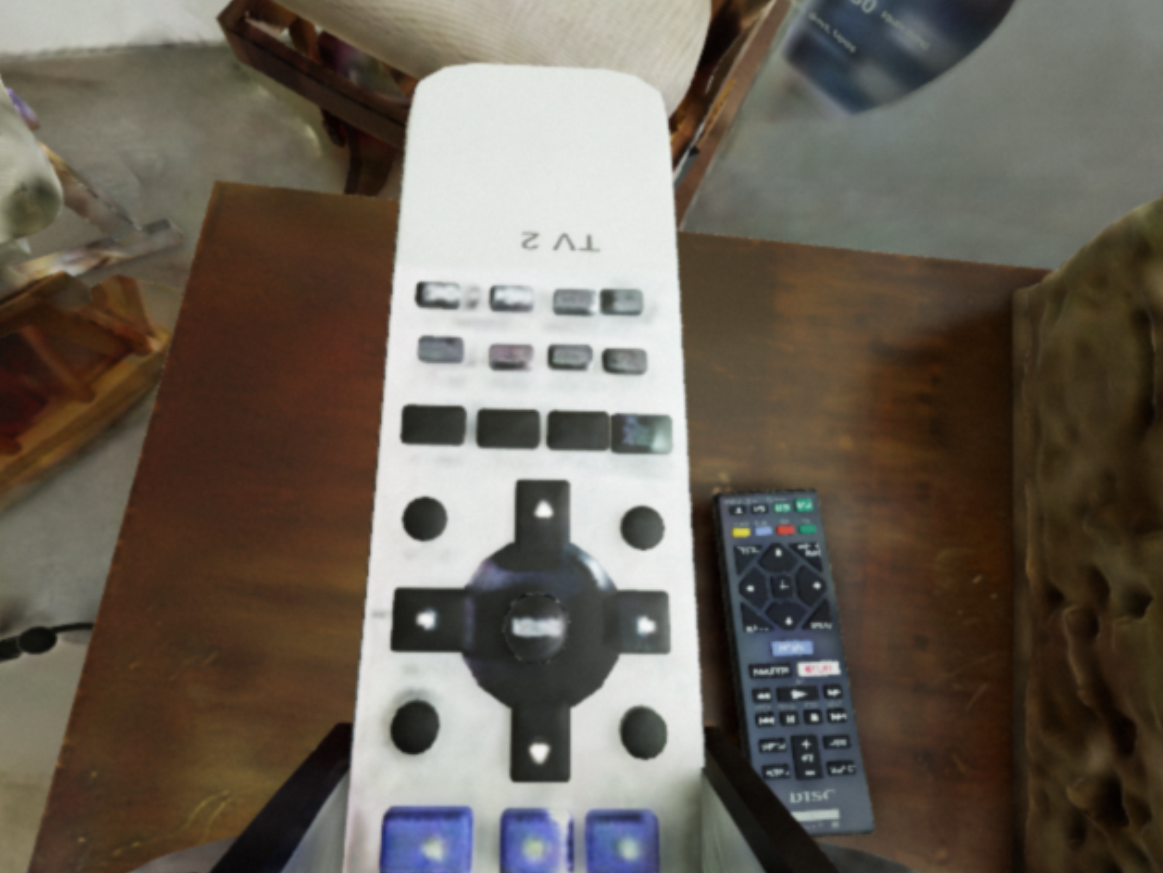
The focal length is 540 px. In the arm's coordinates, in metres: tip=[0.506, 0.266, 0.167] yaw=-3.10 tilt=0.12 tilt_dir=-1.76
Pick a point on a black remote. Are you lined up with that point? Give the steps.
Black remote: at (773, 562)
Spot straight below the gripper: (521, 655)
Offset right in the image ≈ 0.102 m
Offset up in the image ≈ 0.033 m
Image right, in the arm's axes = (cos(yaw), sin(yaw)) = (cos(-3.10), sin(-3.10)) = (-0.999, -0.042)
Image up, in the arm's axes = (-sin(yaw), cos(yaw)) = (0.042, -0.999)
Move = offset right × image right + offset up × image up = 0.102 × (-0.999, -0.042) + 0.033 × (0.042, -0.999) = (-0.101, -0.037) m
Target = tip + move = (0.506, 0.266) + (-0.101, -0.037) = (0.405, 0.229) m
Distance to move = √((-0.101)² + (-0.037)²) = 0.108 m
Lined up (within 0.02 m)? 0.108 ≥ 0.02, so no
